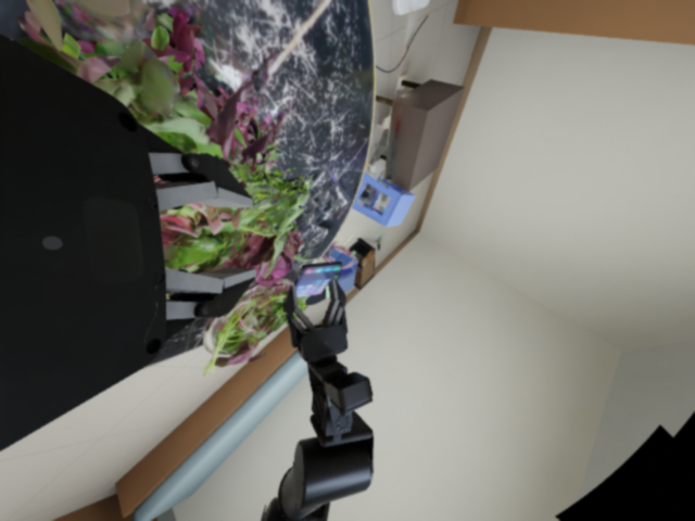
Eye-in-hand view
Question: What depth would a depth sensor at the camera report for the phone located at (321, 272)?
Answer: 33.2 cm

Question: Check whether the distance from the camera to the spot at (228, 138) is below 32 cm. (Y/N)
Answer: Y

Question: Am I right that the spot at (230, 159) is closer to the camera than the salad greens located at (264, 316), or not? (Y/N)
Answer: Y

Question: What distance separates the spot at (286, 189) from the camera?
Answer: 39.7 cm

Question: Which is the more faraway one, the spot at (356, 37) or the spot at (184, 306)?
Answer: the spot at (356, 37)

Question: Checking: how far is the spot at (46, 150) from my camera right now?
Answer: 4.3 cm

